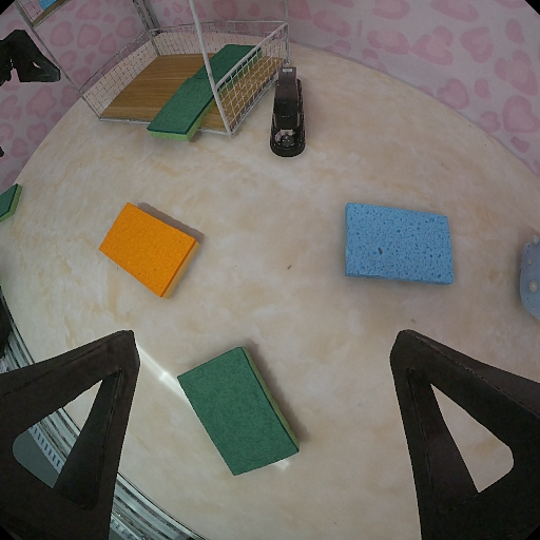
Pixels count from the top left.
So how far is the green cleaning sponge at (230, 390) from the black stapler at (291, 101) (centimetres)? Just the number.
28.7
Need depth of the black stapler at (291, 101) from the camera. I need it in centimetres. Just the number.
22.5
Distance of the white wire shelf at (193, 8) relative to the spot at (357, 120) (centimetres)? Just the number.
24.0
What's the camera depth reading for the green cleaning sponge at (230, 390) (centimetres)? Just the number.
20.7
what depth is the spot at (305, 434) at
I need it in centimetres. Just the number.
20.8
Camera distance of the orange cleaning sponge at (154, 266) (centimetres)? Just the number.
24.4
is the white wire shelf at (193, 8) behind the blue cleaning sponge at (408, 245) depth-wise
No.
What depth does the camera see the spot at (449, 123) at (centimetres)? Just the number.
27.5
